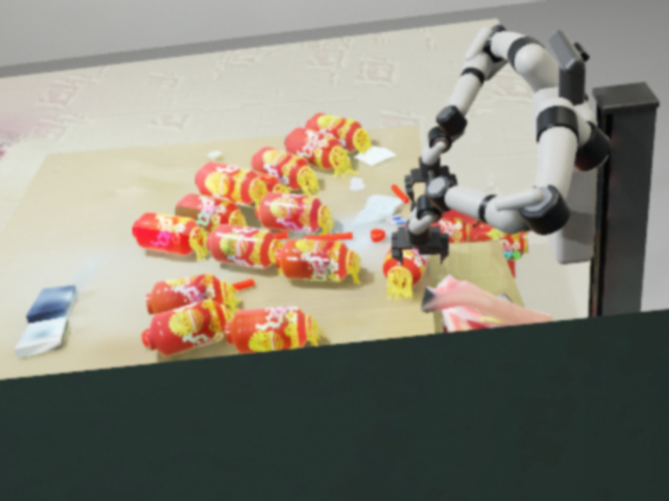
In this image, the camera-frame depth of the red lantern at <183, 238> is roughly 9.1 ft.
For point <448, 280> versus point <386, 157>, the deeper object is point <386, 157>.
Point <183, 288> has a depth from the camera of 8.2 ft.
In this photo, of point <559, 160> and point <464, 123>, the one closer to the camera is point <559, 160>.
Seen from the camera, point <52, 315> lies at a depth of 8.6 ft.
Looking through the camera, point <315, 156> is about 10.2 ft away.
